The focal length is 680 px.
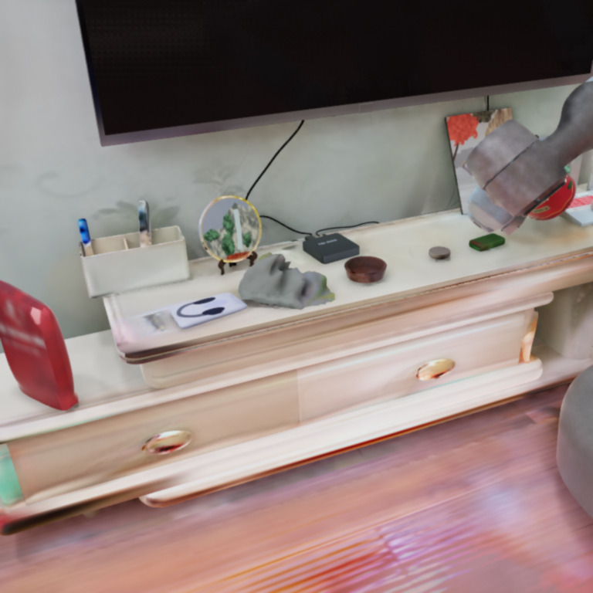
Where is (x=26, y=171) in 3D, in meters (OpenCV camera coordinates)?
(-0.559, -0.258, 1.413)

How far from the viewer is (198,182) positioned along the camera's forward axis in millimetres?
1558

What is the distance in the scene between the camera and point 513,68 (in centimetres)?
161.8

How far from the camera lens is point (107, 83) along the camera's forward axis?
4.318 feet

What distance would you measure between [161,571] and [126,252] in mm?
641

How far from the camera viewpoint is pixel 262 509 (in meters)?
1.474

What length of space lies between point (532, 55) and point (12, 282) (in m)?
1.308

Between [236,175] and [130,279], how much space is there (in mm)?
357

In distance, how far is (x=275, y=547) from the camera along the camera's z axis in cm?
138.3

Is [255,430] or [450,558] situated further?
[255,430]

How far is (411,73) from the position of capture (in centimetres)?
153.1

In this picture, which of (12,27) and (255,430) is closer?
(12,27)

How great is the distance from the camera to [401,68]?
4.979 feet

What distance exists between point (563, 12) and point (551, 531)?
1.167 meters

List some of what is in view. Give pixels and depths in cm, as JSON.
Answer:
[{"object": "small black box", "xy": [330, 252], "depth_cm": 153.0}, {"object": "reddish-brown dish", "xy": [374, 265], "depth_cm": 147.6}, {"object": "green rounded block", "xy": [499, 241], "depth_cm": 155.1}, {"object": "decorative round plate", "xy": [241, 235], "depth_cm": 149.7}, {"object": "cream desk organiser", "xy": [127, 272], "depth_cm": 142.6}, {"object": "red container", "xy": [38, 353], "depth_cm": 123.7}]

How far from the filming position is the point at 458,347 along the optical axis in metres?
1.582

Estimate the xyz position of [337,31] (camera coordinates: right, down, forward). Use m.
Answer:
(0.087, -0.556, 1.430)

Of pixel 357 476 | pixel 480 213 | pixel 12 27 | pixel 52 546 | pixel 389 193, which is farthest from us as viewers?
pixel 389 193
